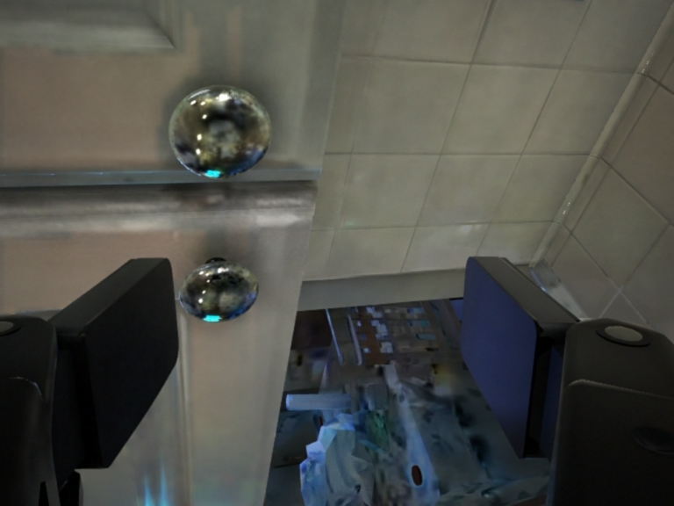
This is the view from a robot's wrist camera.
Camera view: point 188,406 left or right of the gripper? left
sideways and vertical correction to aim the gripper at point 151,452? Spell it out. twelve centimetres left, eighteen centimetres down
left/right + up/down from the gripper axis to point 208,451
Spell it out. eight centimetres left, eighteen centimetres down
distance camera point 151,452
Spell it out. thirty-five centimetres
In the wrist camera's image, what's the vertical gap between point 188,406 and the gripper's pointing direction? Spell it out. thirteen centimetres down
